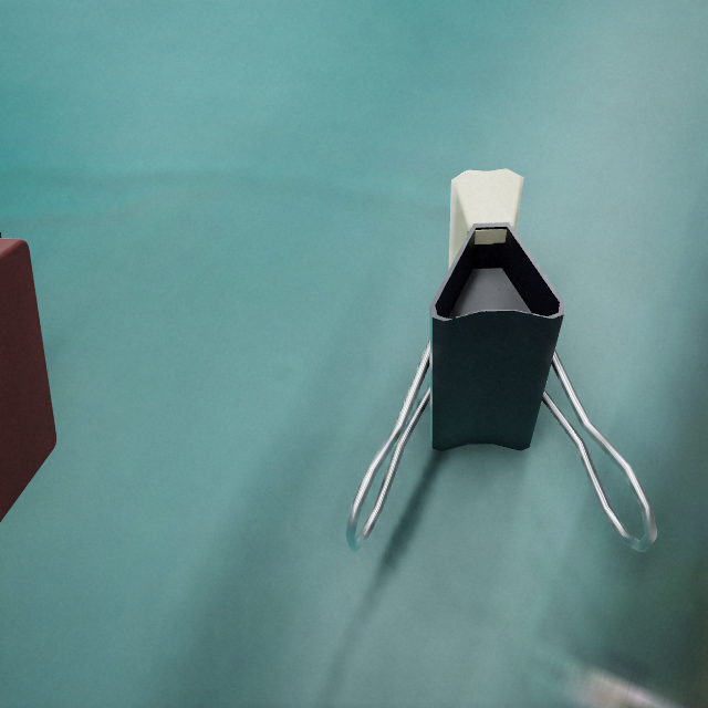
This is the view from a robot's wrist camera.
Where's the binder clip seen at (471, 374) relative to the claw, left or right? right
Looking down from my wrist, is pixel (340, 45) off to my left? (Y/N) Y
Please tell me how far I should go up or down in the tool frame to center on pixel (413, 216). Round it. down 1 centimeter
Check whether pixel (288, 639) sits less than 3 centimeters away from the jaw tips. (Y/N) N
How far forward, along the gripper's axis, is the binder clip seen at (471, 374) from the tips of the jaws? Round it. 3 centimeters
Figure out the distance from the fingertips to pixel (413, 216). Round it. 9 centimeters
